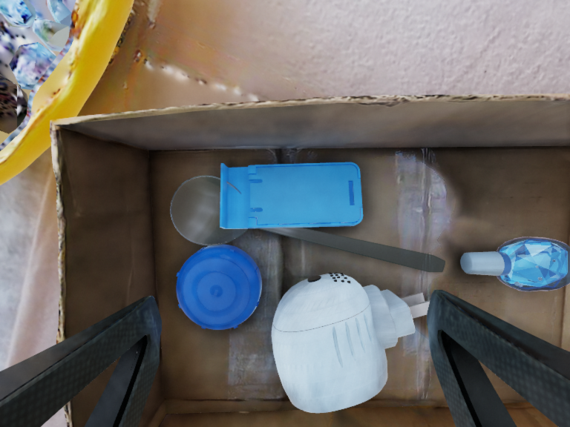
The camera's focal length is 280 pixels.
[request] depth of the spot at pixel (428, 239)
[reply] Around 171 mm
[request] What distance separates the small blue bottle at pixel (542, 270) from the blue phone stand at pixel (300, 184)?
[reply] Around 140 mm
[request] distance the round blue container at pixel (203, 291) and the spot at pixel (393, 144)
[reply] Around 136 mm
